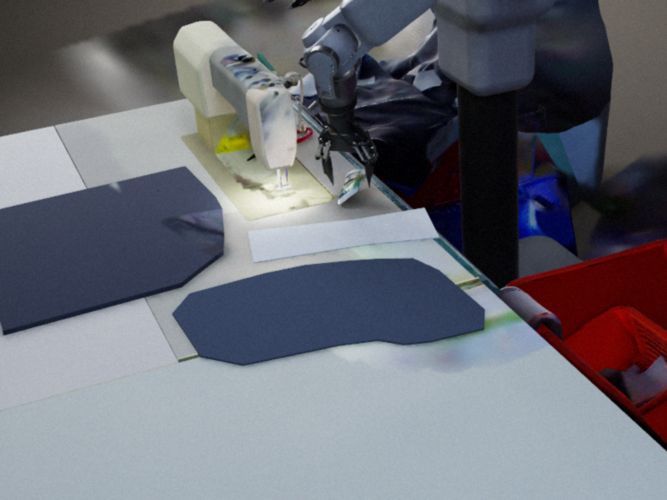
Need depth of the dark blue fabric panel at pixel (414,288) from the camera. Measure in centimeters.
Answer: Approx. 193 cm.
How far is the sewing machine at pixel (238,84) from me, looking through this camera (centimeters)?
Answer: Approx. 224 cm.
From where this photo was taken, how far away is the mottled rag at pixel (353,185) (centimeters)?
Answer: Approx. 223 cm.
Depth check: which is nearer the camera, the spot at pixel (298,294) or the spot at pixel (50,154)?
Answer: The spot at pixel (298,294).
